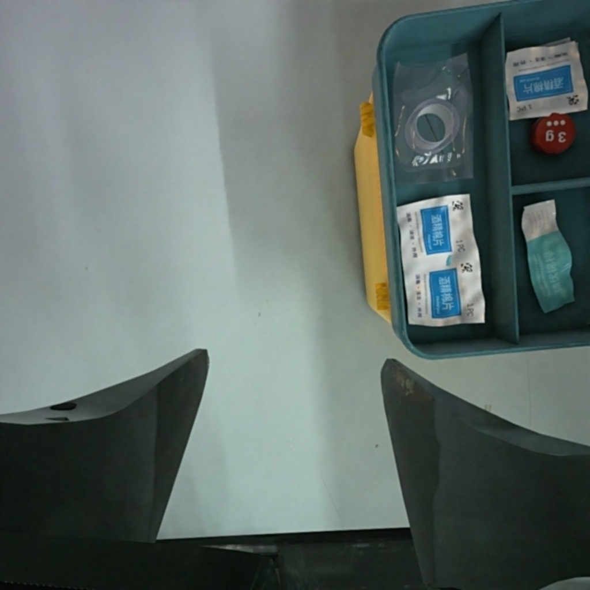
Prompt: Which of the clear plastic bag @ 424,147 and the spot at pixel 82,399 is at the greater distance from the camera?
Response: the clear plastic bag @ 424,147

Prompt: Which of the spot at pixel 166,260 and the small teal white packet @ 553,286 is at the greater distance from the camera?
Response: the spot at pixel 166,260

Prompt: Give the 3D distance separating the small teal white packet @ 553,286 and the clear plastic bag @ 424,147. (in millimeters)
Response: 133 mm

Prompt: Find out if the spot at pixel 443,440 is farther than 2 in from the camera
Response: yes

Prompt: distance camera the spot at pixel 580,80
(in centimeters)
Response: 21.4 cm

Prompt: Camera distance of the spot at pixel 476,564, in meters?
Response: 0.072 m

